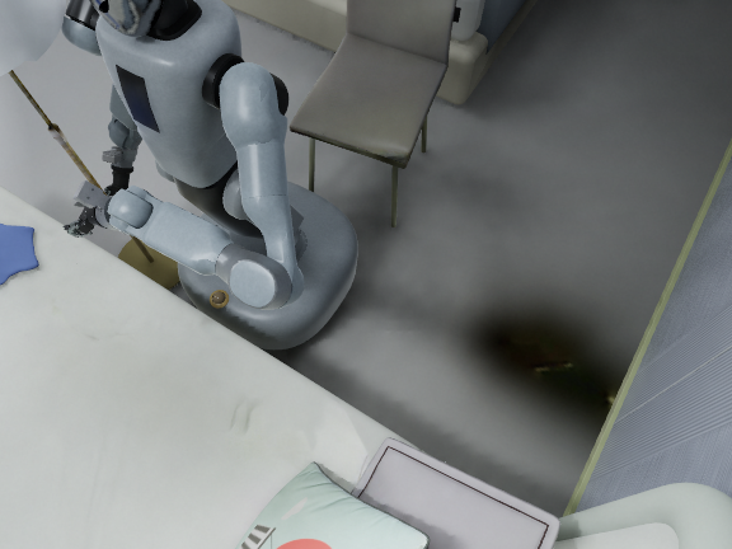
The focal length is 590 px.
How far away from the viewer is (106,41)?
1046 mm

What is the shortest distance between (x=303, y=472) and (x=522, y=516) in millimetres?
482

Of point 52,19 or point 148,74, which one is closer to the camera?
point 148,74

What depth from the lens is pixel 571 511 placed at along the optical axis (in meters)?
1.80

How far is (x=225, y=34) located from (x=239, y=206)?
431 mm

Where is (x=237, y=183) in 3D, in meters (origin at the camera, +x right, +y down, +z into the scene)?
(-0.303, -0.213, 1.368)

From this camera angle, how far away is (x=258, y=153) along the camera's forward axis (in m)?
1.04

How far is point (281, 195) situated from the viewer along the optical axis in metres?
1.07

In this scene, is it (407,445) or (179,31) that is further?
(407,445)

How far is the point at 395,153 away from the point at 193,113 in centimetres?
91.9

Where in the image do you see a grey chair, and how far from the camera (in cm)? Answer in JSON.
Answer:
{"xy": [393, 109], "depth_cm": 199.2}

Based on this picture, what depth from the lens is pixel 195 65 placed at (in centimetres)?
102.7

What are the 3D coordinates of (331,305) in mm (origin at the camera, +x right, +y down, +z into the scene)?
(-117, 102, 1949)

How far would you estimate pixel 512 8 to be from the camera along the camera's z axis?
245.1cm

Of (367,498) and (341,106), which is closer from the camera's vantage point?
(367,498)

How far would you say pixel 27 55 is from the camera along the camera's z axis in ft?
3.53

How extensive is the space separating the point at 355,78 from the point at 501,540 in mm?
1512

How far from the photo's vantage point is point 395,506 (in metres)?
1.26
